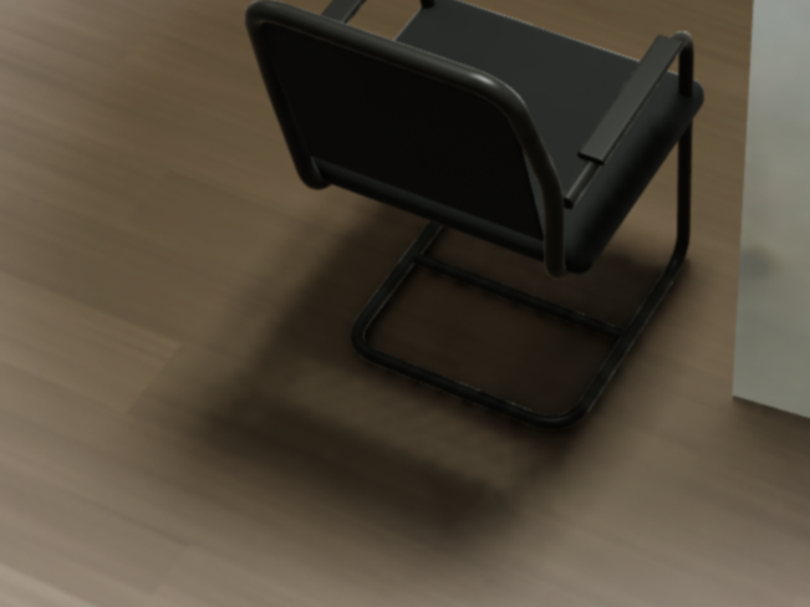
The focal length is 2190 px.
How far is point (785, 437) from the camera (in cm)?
378.1
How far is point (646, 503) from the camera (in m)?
3.69
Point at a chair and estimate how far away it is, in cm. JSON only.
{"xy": [494, 171], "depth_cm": 323.2}
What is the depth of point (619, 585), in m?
3.59
